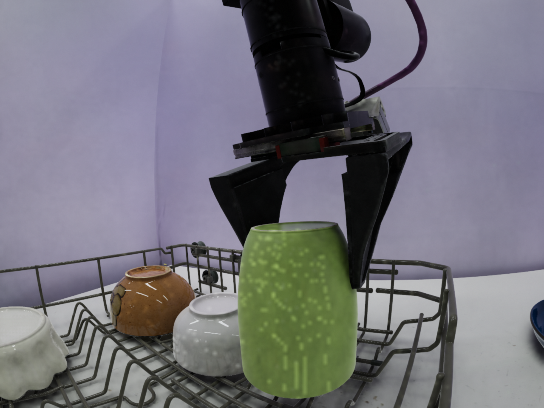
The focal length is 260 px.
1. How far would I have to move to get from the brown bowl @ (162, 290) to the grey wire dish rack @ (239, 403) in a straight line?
around 6.8 inches
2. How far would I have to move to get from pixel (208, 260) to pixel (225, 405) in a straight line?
around 10.8 inches
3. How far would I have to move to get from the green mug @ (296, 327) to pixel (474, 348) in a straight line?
around 9.6 inches
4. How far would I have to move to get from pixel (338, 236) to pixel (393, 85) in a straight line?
around 18.6 inches
